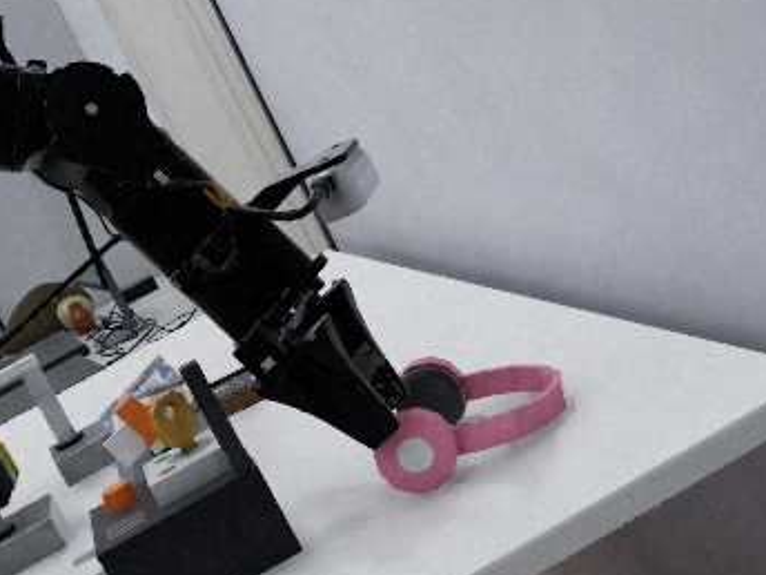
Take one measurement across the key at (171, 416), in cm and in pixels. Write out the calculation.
Actual span: about 3.6 cm
Edge pixels: (160, 397), (191, 451)
Span in pixels = sqrt((191 - 160)^2 + (451 - 397)^2) = 62 px
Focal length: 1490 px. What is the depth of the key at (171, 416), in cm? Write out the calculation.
Distance from the camera = focal length * actual span / span in pixels = 1490 * 3.6 / 62 = 86.5 cm
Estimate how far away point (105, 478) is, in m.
1.257
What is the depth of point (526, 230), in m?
1.196
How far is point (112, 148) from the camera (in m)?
0.772
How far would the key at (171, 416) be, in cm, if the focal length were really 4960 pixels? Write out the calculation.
Distance from the camera = focal length * actual span / span in pixels = 4960 * 3.6 / 62 = 288.0 cm
